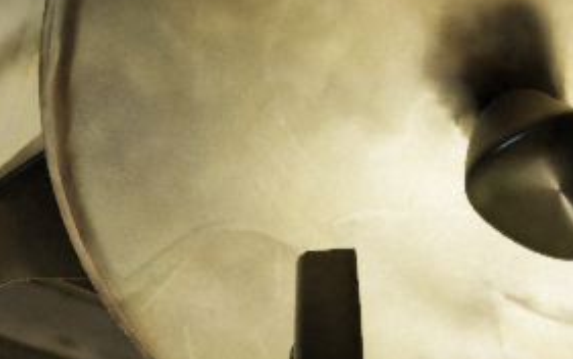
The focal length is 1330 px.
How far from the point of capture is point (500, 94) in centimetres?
21.0

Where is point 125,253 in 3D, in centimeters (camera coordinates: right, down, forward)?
(-2.7, 1.3, 23.0)

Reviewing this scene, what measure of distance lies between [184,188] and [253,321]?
27mm

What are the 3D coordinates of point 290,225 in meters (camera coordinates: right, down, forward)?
(0.001, 0.008, 0.221)

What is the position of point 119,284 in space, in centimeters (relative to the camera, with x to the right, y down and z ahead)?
(-2.9, 1.8, 23.3)

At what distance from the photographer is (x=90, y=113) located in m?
0.220

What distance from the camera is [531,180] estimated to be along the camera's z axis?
0.186 metres

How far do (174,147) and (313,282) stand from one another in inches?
2.88

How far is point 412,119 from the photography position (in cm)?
21.2

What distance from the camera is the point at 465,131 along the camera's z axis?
0.695 ft

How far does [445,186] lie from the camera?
216 millimetres

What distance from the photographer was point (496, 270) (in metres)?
0.222

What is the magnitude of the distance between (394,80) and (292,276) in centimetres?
3.9

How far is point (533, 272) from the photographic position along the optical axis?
222mm

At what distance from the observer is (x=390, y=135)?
21.3cm
